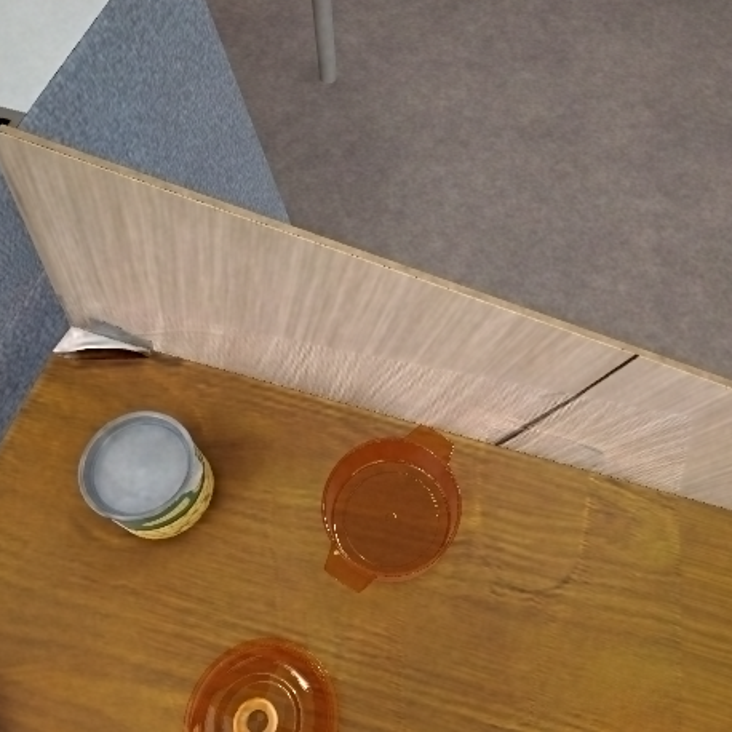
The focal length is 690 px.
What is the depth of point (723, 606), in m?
0.436
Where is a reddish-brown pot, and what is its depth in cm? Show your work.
Pixel: (408, 504)
Endpoints: (379, 438), (400, 581)
Size in pixels = sqrt((400 - 379)^2 + (581 - 438)^2) = 145 px
Actual size ≈ 8.7 cm
Distance from the camera = focal length * actual size / size in pixels = 690 * 8.7 / 145 = 41.4 cm
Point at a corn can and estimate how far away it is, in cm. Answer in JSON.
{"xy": [167, 528], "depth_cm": 42.2}
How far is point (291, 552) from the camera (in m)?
0.440
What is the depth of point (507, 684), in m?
0.411
